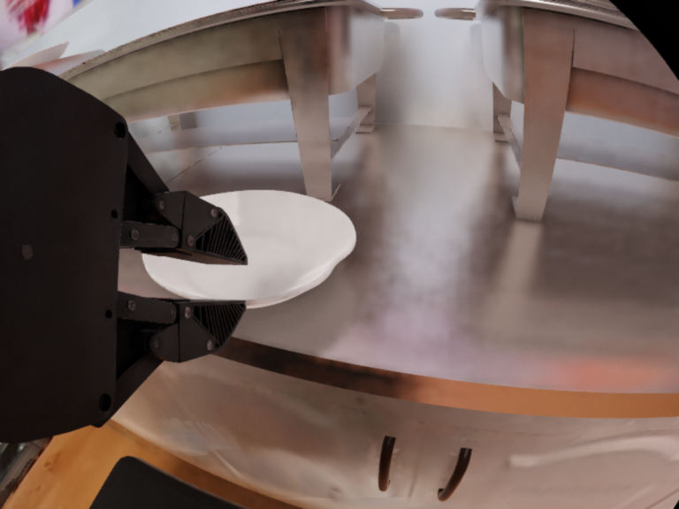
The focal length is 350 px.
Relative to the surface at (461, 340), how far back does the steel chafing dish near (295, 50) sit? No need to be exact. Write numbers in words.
seven centimetres
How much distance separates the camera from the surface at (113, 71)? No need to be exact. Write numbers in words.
thirty-one centimetres
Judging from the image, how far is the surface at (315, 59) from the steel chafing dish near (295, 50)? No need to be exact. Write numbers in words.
two centimetres
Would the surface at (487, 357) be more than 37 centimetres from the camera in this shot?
no
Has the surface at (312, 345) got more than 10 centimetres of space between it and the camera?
yes
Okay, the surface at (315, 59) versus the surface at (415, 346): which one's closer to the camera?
the surface at (415, 346)
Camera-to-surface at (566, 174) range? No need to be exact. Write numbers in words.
thirty-nine centimetres
